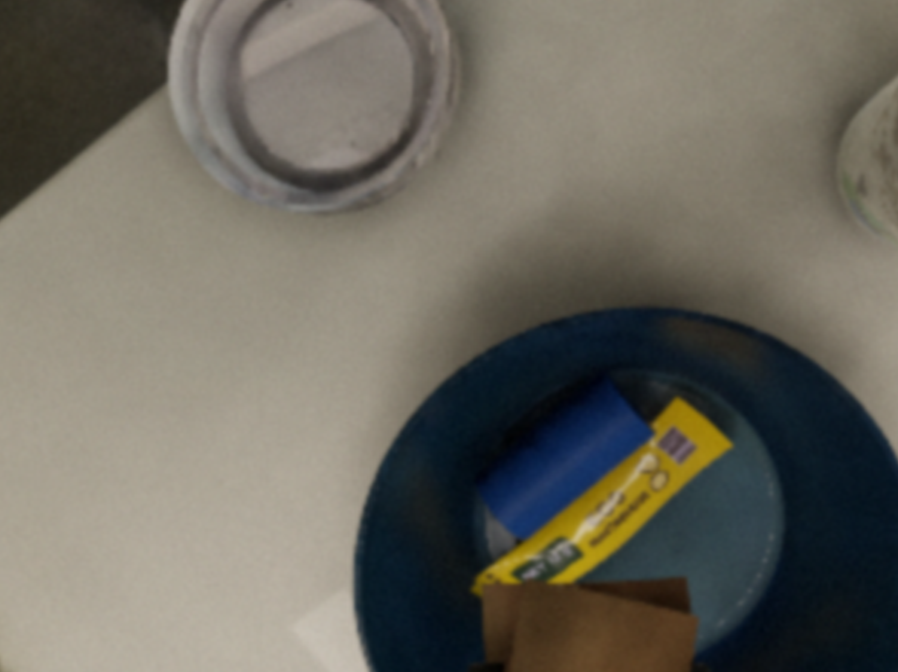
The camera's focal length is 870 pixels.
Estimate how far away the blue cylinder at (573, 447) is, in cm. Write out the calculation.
True size ≈ 6.1 cm
Edges: (495, 513), (631, 400)
Size in the image = √((631 - 495)² + (513 - 400)²) = 177 px
Distance from the camera = focal length × true size / size in the image = 870 × 6.1 / 177 = 30.0 cm
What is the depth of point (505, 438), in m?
0.324
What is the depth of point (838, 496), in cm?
29.6
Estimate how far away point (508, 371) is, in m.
0.275
